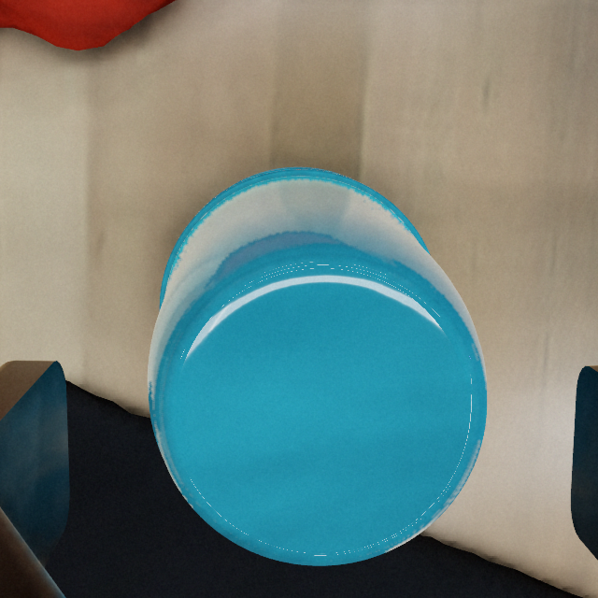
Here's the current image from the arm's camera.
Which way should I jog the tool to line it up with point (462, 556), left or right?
right
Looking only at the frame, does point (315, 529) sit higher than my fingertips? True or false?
false
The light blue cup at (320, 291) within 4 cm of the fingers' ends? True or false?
true
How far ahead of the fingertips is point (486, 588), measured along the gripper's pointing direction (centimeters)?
14.0 cm
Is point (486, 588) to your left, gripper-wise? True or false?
false
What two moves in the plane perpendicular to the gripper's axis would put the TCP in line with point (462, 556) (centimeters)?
right by 5.2 cm, then down by 8.5 cm
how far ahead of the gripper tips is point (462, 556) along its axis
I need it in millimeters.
147 mm
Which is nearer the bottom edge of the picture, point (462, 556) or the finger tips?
point (462, 556)
